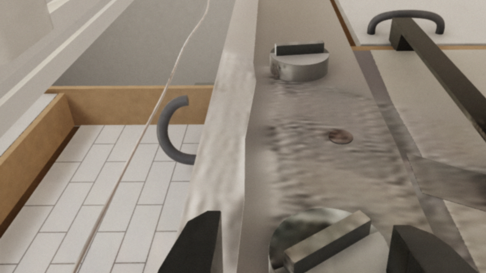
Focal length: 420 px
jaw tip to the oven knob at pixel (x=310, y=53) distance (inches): 7.2
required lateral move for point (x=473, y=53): right
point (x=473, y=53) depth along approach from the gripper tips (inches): 8.5
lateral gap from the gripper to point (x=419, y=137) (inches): 2.7 to the right
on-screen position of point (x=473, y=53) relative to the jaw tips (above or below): above
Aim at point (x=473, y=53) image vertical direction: up
